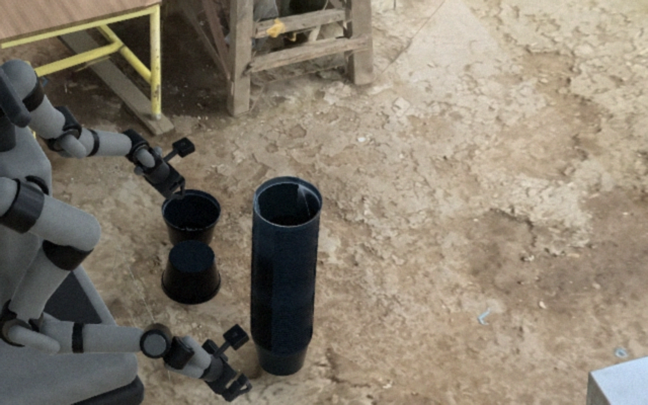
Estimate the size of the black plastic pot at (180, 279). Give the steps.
True size ~ 15.6 cm
Edges: (190, 240), (190, 304)
Apparent size = 304 - 240 = 64 px
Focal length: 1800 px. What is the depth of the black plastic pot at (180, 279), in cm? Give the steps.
Depth = focal length * true size / apparent size = 1800 * 15.6 / 64 = 438.8 cm
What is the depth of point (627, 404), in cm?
373.2
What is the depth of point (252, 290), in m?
3.999
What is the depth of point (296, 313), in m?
3.997
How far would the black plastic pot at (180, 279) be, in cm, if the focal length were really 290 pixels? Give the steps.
Depth = focal length * true size / apparent size = 290 * 15.6 / 64 = 70.7 cm
